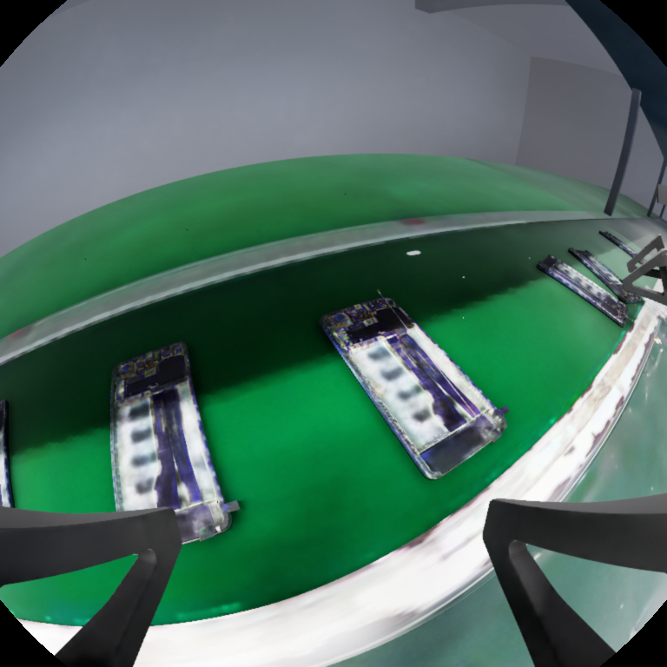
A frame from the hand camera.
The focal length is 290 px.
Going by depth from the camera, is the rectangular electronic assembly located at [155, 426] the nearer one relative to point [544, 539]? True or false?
false
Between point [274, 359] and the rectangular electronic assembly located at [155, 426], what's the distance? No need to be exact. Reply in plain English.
It's about 11 cm.
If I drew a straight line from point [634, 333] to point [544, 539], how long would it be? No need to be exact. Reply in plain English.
42 cm or so.
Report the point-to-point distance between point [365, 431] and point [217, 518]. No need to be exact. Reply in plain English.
11 cm
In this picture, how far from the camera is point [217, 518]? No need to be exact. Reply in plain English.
The camera is 14 cm from point [217, 518].
